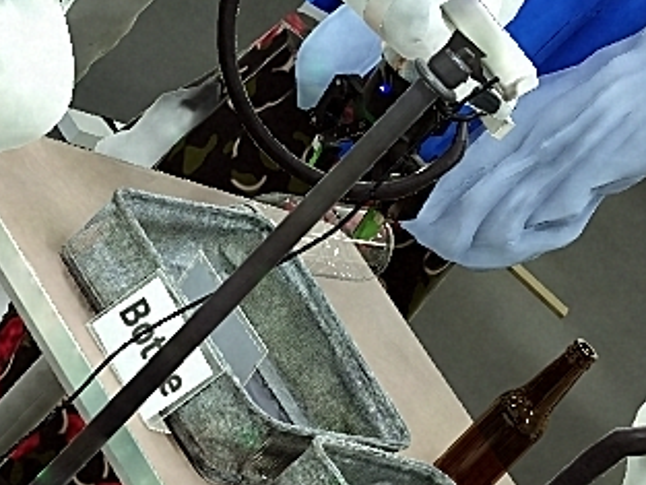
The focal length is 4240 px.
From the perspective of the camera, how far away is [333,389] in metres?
3.737

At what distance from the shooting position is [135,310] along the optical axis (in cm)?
358.7

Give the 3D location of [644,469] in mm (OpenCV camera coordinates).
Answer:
(209, 148, 2754)

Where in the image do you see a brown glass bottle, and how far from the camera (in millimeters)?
(488, 434), 3832 millimeters

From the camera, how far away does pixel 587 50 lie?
4.282m

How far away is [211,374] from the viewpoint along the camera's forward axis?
3.533m

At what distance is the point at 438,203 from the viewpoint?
4296mm

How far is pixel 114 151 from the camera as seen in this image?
455.0 cm

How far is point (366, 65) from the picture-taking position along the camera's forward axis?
13.994ft

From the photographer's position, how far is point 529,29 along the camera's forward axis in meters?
4.237
